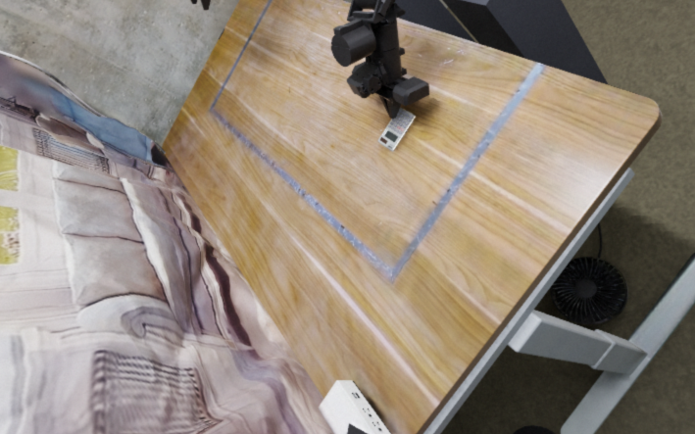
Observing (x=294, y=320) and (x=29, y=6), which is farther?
(x=29, y=6)

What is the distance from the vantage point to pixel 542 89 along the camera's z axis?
2.576 feet

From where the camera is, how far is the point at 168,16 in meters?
1.61

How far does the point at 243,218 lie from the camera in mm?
1280

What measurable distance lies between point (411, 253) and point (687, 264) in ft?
3.00

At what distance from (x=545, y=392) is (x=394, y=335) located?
0.88 meters

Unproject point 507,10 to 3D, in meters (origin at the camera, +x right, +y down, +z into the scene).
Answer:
(0.331, -0.428, 0.959)

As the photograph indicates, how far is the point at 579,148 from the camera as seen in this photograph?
71.5 cm

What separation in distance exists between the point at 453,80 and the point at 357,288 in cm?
45.7

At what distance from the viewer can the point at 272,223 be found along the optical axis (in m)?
1.19

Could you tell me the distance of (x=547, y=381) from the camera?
57.35 inches

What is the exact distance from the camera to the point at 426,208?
0.88 m

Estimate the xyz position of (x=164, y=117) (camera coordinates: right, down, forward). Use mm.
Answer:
(-705, -384, 1775)

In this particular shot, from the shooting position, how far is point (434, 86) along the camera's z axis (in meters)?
0.95

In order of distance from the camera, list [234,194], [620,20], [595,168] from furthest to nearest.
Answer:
[620,20] → [234,194] → [595,168]

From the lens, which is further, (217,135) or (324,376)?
(217,135)

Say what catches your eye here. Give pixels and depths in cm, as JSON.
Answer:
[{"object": "calculator", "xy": [391, 143], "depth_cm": 97.4}, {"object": "floor fan", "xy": [595, 296], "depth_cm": 135.3}, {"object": "white box", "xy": [344, 408], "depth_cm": 81.7}]

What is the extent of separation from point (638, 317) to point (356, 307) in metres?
0.93
